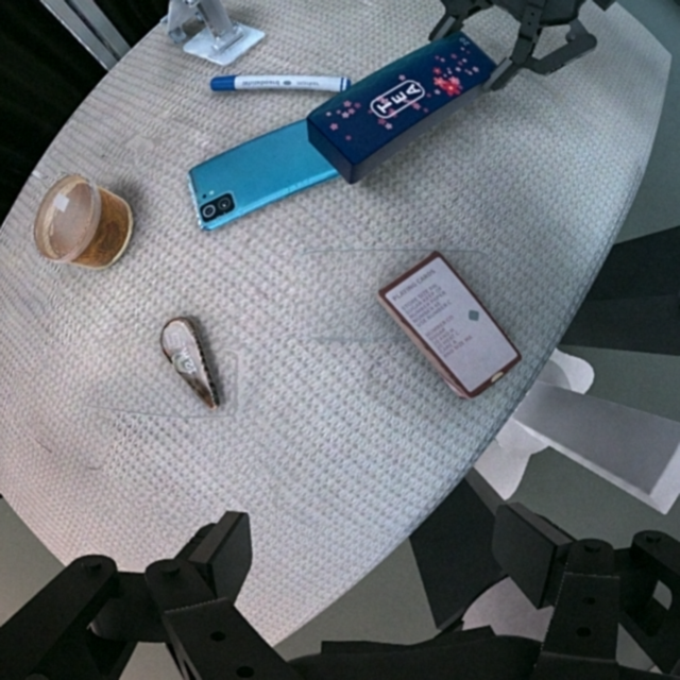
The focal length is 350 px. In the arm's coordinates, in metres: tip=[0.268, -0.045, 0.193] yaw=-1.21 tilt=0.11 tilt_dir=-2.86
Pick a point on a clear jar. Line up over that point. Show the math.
Clear jar: at (103, 245)
Spot straight below the gripper: (356, 411)
Error right in the picture ~ -0.221 m
Error up in the picture ~ 0.145 m
Picture right, in the arm's axes = (cos(yaw), sin(yaw)) = (cos(-1.21), sin(-1.21)) = (0.353, -0.936)
Picture up, in the arm's axes = (-sin(yaw), cos(yaw)) = (0.936, 0.353)
Move = error right * picture right + error up * picture up = -0.221 * (0.353, -0.936) + 0.145 * (0.936, 0.353) = (0.058, 0.258) m
New position = tip + move = (0.268, -0.045) + (0.058, 0.258) = (0.326, 0.213) m
Distance to move = sqrt(0.058**2 + 0.258**2) = 0.264 m
Already lined up (within 0.02 m)? 0.264 >= 0.02, so no
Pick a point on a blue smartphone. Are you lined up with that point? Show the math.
Blue smartphone: at (274, 166)
Spot straight below the gripper: (356, 411)
Error right in the picture ~ -0.070 m
Error up in the picture ~ 0.211 m
Picture right, in the arm's axes = (cos(yaw), sin(yaw)) = (cos(-1.21), sin(-1.21)) = (0.353, -0.936)
Picture up, in the arm's axes = (-sin(yaw), cos(yaw)) = (0.936, 0.353)
Move = error right * picture right + error up * picture up = -0.070 * (0.353, -0.936) + 0.211 * (0.936, 0.353) = (0.173, 0.140) m
New position = tip + move = (0.268, -0.045) + (0.173, 0.140) = (0.441, 0.095) m
Distance to move = sqrt(0.173**2 + 0.140**2) = 0.223 m
Lined up (within 0.02 m)? 0.223 >= 0.02, so no
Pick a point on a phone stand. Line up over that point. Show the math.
Phone stand: at (228, 38)
Spot straight below the gripper: (356, 411)
Error right in the picture ~ -0.129 m
Error up in the picture ~ 0.379 m
Picture right, in the arm's axes = (cos(yaw), sin(yaw)) = (cos(-1.21), sin(-1.21)) = (0.353, -0.936)
Picture up, in the arm's axes = (-sin(yaw), cos(yaw)) = (0.936, 0.353)
Move = error right * picture right + error up * picture up = -0.129 * (0.353, -0.936) + 0.379 * (0.936, 0.353) = (0.309, 0.255) m
New position = tip + move = (0.268, -0.045) + (0.309, 0.255) = (0.577, 0.210) m
Distance to move = sqrt(0.309**2 + 0.255**2) = 0.401 m
Already lined up (within 0.02 m)? 0.401 >= 0.02, so no
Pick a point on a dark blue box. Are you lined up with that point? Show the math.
Dark blue box: at (462, 69)
Spot straight below the gripper: (356, 411)
Error right in the picture ~ 0.082 m
Error up in the picture ~ 0.271 m
Picture right, in the arm's axes = (cos(yaw), sin(yaw)) = (cos(-1.21), sin(-1.21)) = (0.353, -0.936)
Picture up, in the arm's axes = (-sin(yaw), cos(yaw)) = (0.936, 0.353)
Move = error right * picture right + error up * picture up = 0.082 * (0.353, -0.936) + 0.271 * (0.936, 0.353) = (0.283, 0.019) m
New position = tip + move = (0.268, -0.045) + (0.283, 0.019) = (0.551, -0.026) m
Distance to move = sqrt(0.283**2 + 0.019**2) = 0.284 m
Lined up (within 0.02 m)? 0.284 >= 0.02, so no
